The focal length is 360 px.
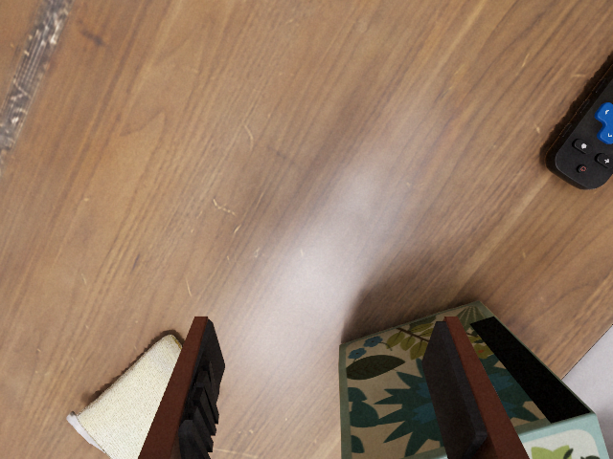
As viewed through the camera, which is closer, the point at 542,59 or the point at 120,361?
the point at 542,59

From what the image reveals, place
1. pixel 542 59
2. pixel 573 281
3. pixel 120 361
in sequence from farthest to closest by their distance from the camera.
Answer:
pixel 120 361 → pixel 573 281 → pixel 542 59

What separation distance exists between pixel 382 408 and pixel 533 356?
0.085 meters

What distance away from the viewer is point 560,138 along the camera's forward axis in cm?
23.4

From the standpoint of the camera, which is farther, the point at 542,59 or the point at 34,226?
the point at 34,226

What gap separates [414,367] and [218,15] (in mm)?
268

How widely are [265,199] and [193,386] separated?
0.605ft

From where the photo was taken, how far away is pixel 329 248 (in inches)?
10.84

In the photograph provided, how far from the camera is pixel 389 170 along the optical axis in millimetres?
261

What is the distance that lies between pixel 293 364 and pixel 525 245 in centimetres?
20.1

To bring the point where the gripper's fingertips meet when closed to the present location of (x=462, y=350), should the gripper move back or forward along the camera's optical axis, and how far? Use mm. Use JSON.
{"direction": "back", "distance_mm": 18}

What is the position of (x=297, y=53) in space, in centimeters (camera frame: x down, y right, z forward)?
(-12.3, -0.6, 25.0)

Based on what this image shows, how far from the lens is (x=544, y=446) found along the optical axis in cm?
15.2

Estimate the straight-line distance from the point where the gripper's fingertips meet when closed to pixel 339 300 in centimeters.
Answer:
15.9

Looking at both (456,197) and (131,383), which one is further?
(131,383)

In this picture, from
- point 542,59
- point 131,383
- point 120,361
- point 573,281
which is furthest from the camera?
point 120,361

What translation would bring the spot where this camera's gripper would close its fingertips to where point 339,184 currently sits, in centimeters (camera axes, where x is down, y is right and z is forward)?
(-7.3, 1.8, 13.9)

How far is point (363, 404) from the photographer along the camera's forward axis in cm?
21.0

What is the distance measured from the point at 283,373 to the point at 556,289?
0.726ft

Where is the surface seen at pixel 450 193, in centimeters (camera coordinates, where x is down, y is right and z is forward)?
(-2.6, 10.4, 26.0)

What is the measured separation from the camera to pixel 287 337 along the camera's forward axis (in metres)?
0.293

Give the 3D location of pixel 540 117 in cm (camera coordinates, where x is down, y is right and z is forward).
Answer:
(-7.7, 16.0, 24.5)

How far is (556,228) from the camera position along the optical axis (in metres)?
0.259

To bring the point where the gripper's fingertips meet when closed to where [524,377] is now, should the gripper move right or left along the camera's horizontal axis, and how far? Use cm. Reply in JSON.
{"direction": "right", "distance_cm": 10.3}

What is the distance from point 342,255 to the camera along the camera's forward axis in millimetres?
276

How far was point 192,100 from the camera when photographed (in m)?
0.262

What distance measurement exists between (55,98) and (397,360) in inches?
12.26
